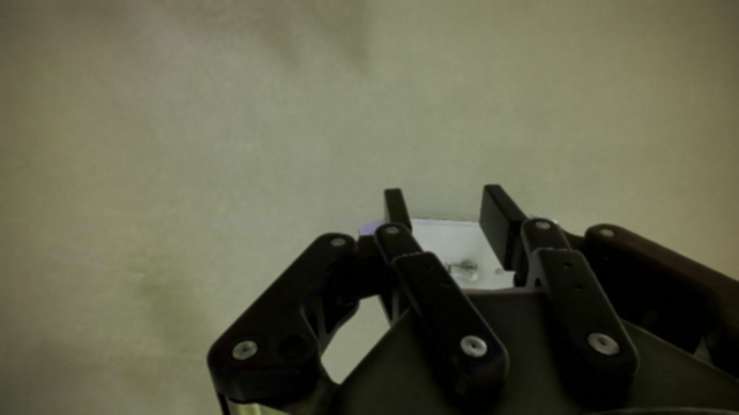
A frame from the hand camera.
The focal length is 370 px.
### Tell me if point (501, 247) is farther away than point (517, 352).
Yes

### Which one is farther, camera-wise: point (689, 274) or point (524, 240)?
Point (524, 240)

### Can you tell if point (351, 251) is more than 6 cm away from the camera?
Yes

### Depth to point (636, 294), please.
11.8 cm

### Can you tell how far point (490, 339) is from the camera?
7.4 cm

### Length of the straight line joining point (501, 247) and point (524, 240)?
2.3 cm

